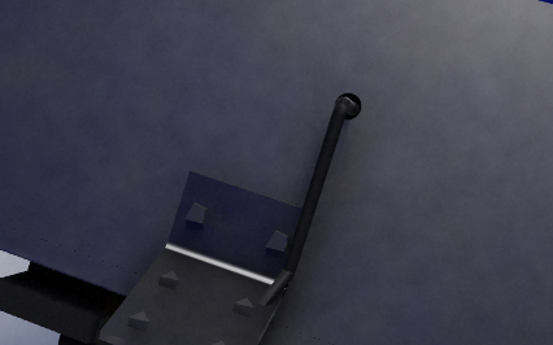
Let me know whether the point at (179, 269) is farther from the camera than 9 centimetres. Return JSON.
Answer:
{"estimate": true}
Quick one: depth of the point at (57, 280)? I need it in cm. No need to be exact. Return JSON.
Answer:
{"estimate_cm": 24}
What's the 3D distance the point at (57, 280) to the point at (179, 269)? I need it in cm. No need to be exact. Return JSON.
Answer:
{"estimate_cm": 5}
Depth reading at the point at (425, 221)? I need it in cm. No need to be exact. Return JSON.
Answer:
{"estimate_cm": 21}
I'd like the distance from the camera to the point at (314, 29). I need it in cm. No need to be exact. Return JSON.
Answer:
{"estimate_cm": 21}
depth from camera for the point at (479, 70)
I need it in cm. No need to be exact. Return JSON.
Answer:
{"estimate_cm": 21}
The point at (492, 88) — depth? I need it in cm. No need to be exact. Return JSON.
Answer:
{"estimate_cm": 21}
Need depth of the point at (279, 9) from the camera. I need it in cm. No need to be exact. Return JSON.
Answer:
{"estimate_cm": 21}
